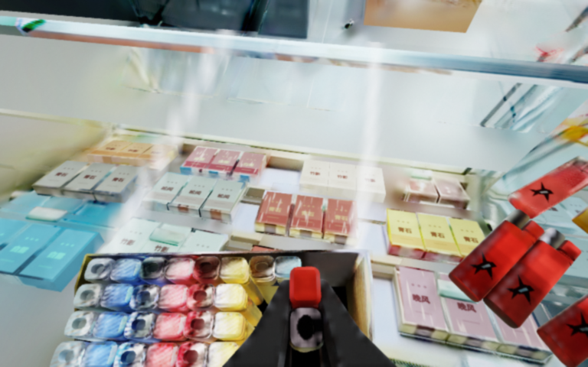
Is the red lighter seen at 481,280 on the left or right of the gripper as seen in the photo?
a: left b: right
b
Along the gripper's pointing direction, how far is the fingertip plane from the red lighter seen at 481,280?
a: 68mm b: 32mm
a
